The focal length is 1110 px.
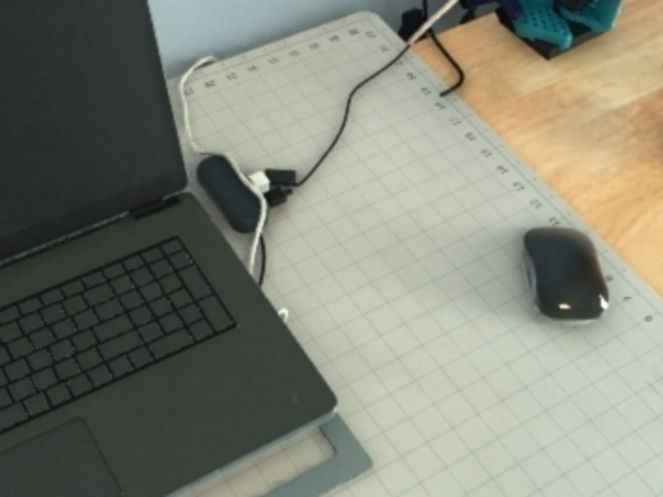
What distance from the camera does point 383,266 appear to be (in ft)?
3.271

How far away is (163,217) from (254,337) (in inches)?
5.63

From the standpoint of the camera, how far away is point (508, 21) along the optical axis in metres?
1.197

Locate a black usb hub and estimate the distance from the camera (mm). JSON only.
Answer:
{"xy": [238, 215], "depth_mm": 994}

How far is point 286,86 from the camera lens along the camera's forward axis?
3.725 ft

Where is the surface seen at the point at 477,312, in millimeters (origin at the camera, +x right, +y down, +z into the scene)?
(126, 55, 973)

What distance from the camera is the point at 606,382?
938mm

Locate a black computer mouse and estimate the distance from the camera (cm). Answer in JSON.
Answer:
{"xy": [559, 253], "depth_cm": 97.6}

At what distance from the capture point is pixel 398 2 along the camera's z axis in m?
1.278

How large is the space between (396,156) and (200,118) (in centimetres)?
19.8

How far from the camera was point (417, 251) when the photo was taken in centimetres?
101.1

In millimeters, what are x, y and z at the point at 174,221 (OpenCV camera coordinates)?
(-134, -23, 947)

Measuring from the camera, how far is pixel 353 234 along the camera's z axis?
1017 mm

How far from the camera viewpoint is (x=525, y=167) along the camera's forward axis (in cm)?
109.0
